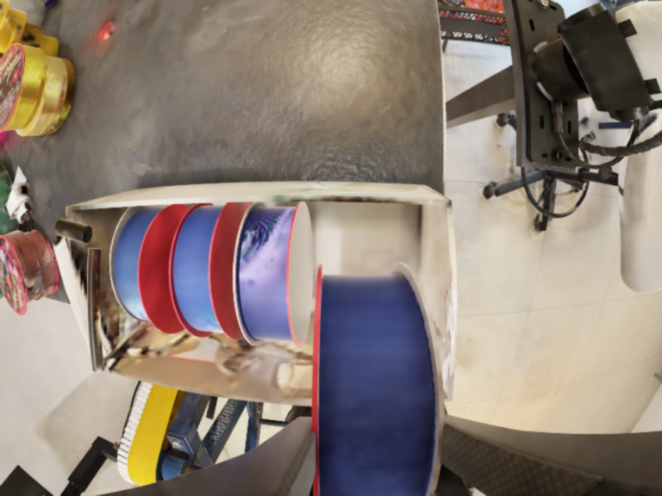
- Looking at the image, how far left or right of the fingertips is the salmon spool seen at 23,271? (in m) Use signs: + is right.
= -0.376
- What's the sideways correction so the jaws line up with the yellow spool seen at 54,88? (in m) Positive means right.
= -0.296
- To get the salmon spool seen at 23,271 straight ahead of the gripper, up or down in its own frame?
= up
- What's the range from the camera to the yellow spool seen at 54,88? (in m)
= 0.179
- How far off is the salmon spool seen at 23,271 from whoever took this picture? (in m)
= 0.217
